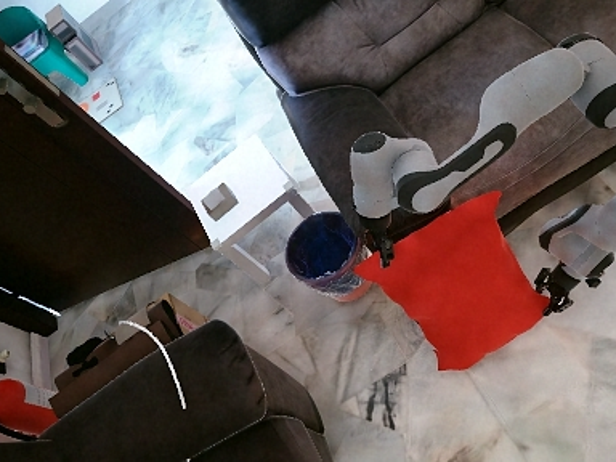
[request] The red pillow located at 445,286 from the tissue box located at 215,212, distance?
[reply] about 0.89 m
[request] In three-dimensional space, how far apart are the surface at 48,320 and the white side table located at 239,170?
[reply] about 1.24 m
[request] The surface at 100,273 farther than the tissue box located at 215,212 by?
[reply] about 0.49 m
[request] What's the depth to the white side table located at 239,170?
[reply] about 2.07 m
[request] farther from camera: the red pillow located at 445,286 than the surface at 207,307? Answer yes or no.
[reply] no
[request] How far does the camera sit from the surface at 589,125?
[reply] about 1.50 m
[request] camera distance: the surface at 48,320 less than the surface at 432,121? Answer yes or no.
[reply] no
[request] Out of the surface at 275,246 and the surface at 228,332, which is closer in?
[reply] the surface at 228,332
